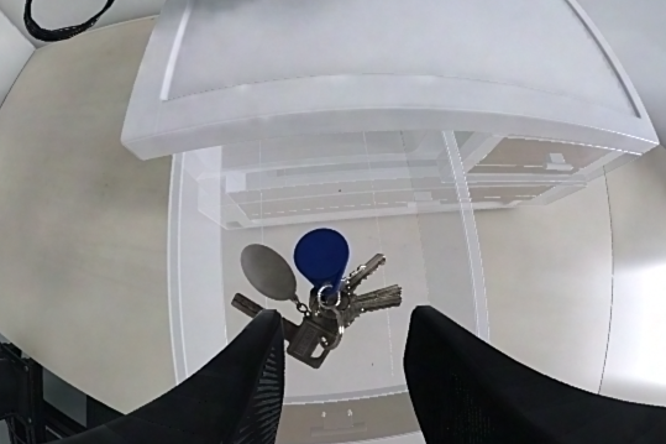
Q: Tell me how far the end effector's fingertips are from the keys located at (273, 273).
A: Around 96 mm, I'd say.
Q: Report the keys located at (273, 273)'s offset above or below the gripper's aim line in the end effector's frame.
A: Move 21 mm down.
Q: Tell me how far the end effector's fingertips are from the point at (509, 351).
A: Around 345 mm, I'd say.
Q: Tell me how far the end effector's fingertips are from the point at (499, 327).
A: Around 329 mm, I'd say.
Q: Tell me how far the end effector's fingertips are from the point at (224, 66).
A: Around 125 mm, I'd say.
